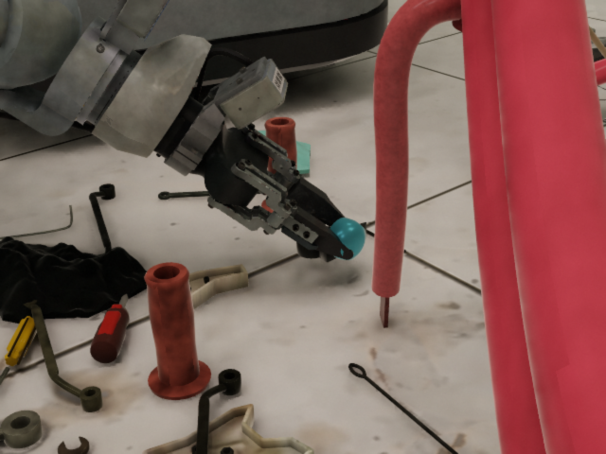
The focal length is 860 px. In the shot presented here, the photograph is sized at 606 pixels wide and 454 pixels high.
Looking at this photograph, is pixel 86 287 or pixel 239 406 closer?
pixel 239 406

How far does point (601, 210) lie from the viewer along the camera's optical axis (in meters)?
0.270

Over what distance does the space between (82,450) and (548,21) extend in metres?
0.373

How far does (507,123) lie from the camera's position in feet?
0.997

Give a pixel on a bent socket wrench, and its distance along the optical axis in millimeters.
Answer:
(89, 398), 554 millimeters

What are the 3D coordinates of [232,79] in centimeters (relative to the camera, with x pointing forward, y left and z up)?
(62.6, 5.2, 10.8)

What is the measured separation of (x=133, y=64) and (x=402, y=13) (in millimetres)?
218

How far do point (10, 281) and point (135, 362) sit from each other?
0.144m

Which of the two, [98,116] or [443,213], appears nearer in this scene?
[98,116]

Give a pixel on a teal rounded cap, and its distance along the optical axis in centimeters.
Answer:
[350, 227], 65.8 centimeters

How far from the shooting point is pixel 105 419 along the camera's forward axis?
0.553 meters

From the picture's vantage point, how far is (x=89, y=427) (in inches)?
21.55

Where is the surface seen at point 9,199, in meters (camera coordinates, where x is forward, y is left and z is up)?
(0.855, 0.293, 0.028)

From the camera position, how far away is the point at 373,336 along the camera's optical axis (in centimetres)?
62.5

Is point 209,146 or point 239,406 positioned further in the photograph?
point 209,146

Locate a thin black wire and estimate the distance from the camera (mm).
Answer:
[364,375], 580 mm

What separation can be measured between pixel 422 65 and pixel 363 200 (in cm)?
44.0

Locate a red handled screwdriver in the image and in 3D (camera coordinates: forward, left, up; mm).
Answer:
[114, 336], at (604, 133, -77)

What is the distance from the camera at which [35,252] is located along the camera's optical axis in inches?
28.37

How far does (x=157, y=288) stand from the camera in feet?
1.757

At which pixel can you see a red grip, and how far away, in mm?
(160, 279), 538 mm

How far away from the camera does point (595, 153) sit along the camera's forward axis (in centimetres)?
28.4

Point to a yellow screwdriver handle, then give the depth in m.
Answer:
(26,333), 0.622 m
